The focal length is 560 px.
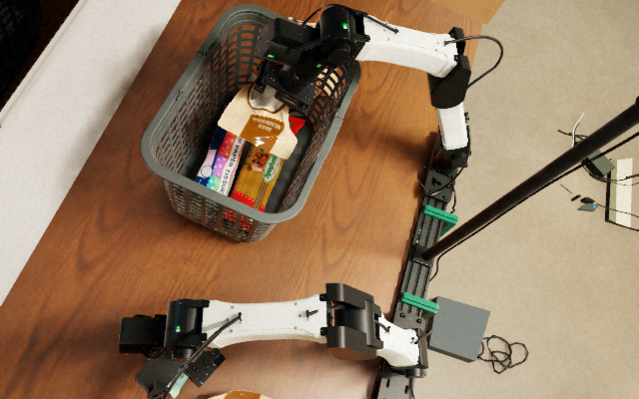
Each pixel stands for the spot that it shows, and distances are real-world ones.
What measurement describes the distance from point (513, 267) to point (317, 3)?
130.5cm

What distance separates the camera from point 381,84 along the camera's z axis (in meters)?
1.495

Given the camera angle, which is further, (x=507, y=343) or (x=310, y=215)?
(x=507, y=343)

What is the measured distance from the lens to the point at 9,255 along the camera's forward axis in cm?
102.2

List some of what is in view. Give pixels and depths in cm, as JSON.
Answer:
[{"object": "blue grey plastic basket", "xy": [296, 173], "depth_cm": 128.5}]

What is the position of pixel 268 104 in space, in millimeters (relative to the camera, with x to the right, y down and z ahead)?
(-100, -186, 1090)

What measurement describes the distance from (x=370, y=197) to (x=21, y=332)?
0.788 m

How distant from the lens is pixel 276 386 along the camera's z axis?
44.16 inches

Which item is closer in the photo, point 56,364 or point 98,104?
point 56,364

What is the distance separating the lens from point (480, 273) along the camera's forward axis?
7.134ft

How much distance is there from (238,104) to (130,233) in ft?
1.200

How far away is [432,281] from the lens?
2.114 m

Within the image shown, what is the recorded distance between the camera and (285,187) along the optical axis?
127.6 centimetres

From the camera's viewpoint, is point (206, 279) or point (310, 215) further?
point (310, 215)

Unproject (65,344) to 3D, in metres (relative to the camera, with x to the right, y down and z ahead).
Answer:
(-0.483, 0.276, 1.066)

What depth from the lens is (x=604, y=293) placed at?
2265 millimetres

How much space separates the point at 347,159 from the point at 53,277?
2.302ft

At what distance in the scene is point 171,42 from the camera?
55.05 inches
